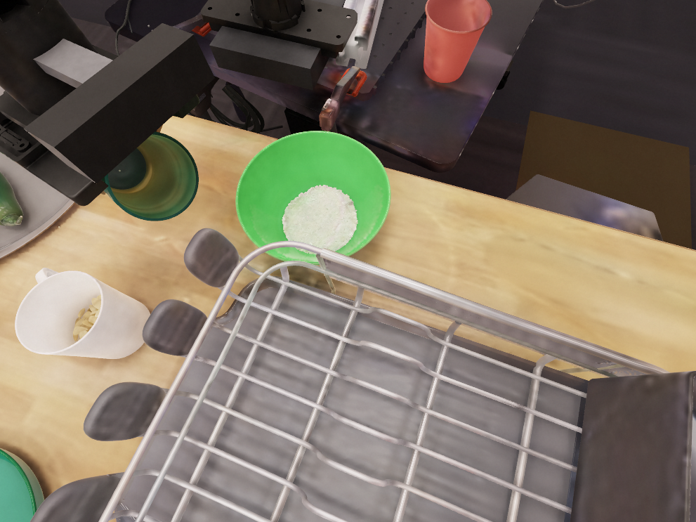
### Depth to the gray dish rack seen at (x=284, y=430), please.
31.1 cm.

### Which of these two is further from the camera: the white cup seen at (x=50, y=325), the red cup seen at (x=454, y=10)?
The red cup.

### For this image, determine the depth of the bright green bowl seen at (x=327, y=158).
40.3 cm.

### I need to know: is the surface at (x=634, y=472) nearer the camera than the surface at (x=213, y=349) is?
Yes.

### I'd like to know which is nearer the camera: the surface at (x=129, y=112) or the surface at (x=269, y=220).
The surface at (x=129, y=112).

